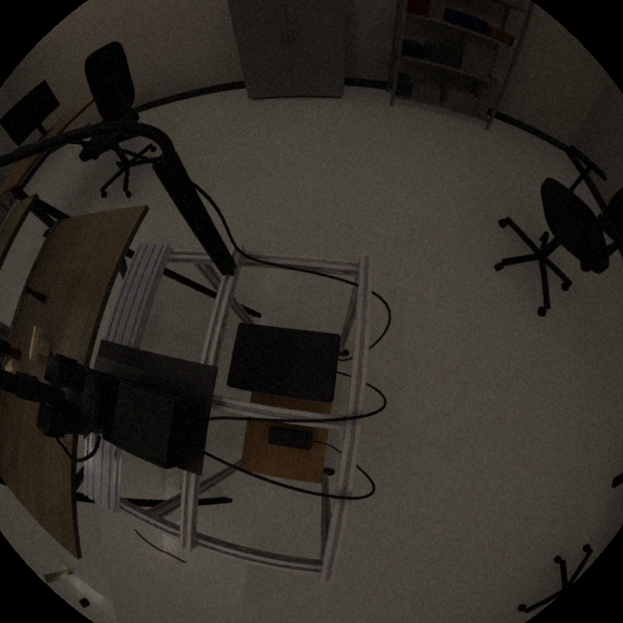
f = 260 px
(1) Which of the two, point (39, 298) or point (139, 517), is further from the camera?
Solution: point (39, 298)
(2) Which of the two, point (296, 568) or point (81, 332), is further from the camera?
Solution: point (81, 332)
(3) Which of the two, point (273, 346) or point (222, 319), is further from the camera?
Solution: point (273, 346)
